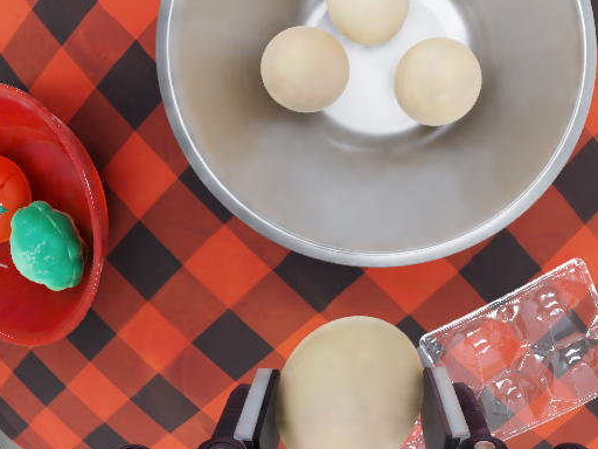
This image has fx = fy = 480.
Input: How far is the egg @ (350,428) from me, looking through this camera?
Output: 115 millimetres
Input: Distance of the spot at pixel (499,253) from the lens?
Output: 276 millimetres
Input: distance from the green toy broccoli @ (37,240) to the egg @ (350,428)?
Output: 223 millimetres
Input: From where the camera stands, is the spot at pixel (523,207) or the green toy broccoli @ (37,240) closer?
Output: the spot at pixel (523,207)
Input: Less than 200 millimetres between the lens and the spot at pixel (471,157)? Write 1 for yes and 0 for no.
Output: 0
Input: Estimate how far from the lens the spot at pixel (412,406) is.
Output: 126 millimetres
